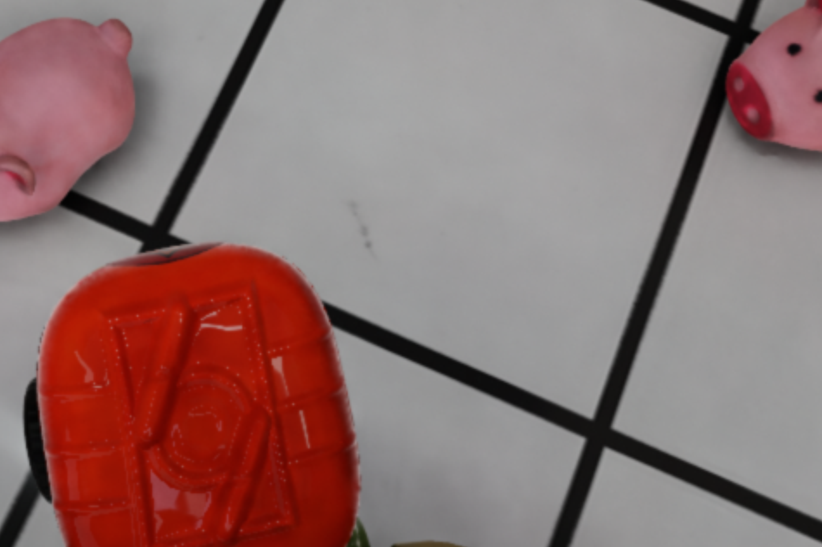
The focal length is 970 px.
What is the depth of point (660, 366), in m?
0.201
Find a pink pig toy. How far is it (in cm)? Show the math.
Position in the image: (70, 71)
Edge pixels: (9, 36), (46, 210)
Size in the image = √((46 - 9)² + (210 - 36)²) = 178 px
Real size ≈ 3.4 cm
Depth = focal length × real size / size in the image = 970 × 3.4 / 178 = 18.5 cm
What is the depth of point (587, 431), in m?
0.197
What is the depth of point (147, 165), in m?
0.206
